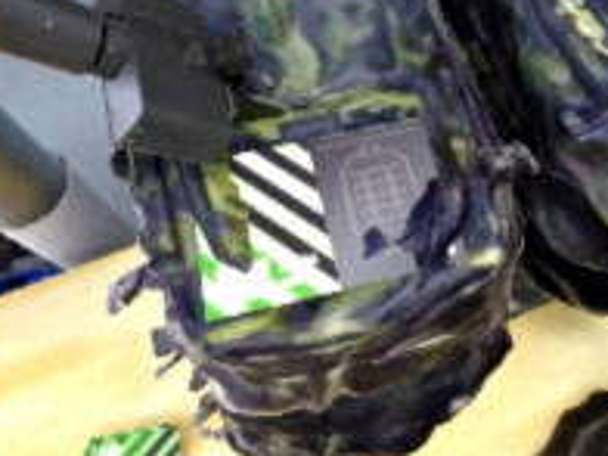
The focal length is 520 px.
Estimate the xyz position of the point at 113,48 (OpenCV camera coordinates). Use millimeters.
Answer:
(-125, -125, 355)

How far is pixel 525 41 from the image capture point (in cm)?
48.1

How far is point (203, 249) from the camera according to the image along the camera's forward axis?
41.2 cm

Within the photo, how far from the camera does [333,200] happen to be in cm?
41.5

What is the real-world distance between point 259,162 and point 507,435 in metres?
0.674

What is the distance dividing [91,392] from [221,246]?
68.0 cm

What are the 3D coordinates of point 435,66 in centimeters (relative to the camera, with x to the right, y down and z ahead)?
(13.4, -16.2, 48.3)

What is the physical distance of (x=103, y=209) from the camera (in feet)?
3.854

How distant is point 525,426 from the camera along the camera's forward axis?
841mm

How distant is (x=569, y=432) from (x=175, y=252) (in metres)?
0.694

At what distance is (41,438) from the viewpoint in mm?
945

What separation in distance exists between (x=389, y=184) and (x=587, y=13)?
0.271 meters

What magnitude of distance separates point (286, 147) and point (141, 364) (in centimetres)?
66.4

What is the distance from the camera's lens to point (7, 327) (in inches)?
40.51

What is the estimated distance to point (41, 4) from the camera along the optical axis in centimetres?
32.1

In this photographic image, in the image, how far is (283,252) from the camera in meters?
0.403

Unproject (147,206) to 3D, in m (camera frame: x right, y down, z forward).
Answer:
(-0.121, -0.022, 0.433)
